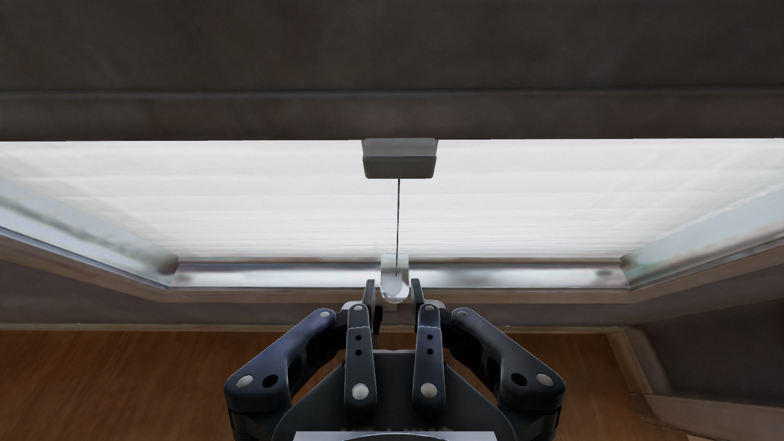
Which of the surface at 18,226 and the surface at 284,214 sits nearer to my fingertips? the surface at 284,214
Tell me whether the jaws would still fall short of the surface at 96,199 once pushed 1.5 in along their axis. yes
what's the side-to-side gap from the fingers to the surface at 96,199
Measure in inches. left 11.3 in
